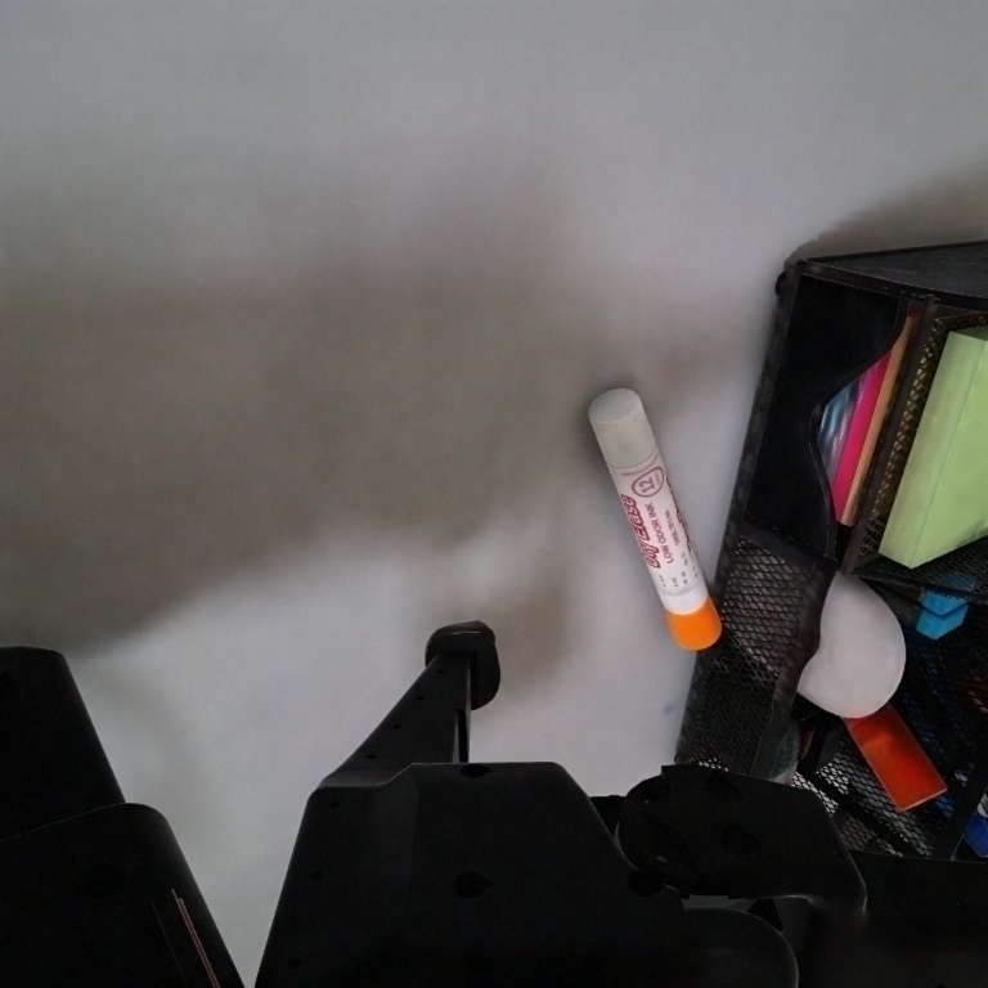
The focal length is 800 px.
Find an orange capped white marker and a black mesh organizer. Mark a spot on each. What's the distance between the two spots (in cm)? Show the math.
Orange capped white marker: at (687, 589), depth ≈ 27.2 cm
Black mesh organizer: at (857, 320), depth ≈ 24.2 cm
Gap in the image plane ≈ 9.5 cm
Depth gap = 27.2 - 24.2 = 3.0 cm
Total distance = sqrt(gap in the image plane^2 + depth gap^2) = sqrt(9.5^2 + 3.0^2) = 10.0 cm
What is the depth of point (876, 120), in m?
0.26
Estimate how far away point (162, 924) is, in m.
0.07
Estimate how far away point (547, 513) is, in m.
0.24
